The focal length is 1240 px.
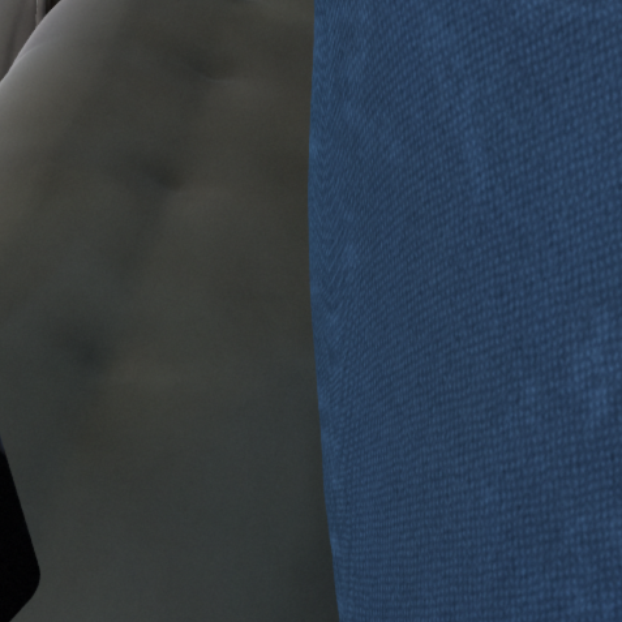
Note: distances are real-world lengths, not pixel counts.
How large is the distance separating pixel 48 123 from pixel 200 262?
0.176 m

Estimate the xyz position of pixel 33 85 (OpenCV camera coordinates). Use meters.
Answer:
(-0.192, -0.157, 0.885)

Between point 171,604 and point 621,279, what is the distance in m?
0.274

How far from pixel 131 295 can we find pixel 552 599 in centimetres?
41.6

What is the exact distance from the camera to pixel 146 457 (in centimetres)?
56.5

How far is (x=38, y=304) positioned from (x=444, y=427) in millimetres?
356

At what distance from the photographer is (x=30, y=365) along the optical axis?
1.988 feet

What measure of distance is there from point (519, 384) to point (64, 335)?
1.215 ft

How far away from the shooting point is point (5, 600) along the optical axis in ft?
0.450

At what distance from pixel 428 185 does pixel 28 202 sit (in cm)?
42.9

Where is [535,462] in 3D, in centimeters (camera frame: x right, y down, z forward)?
(5.6, 3.8, 30.6)

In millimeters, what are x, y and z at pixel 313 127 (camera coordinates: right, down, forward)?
(1, -66, 450)

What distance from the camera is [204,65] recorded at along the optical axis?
3.258 feet

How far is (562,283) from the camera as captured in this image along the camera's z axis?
0.976 feet

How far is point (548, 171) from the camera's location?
0.988ft

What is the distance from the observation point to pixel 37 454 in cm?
55.1

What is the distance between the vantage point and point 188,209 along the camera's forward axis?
30.57 inches

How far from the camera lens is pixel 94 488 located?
1.774ft
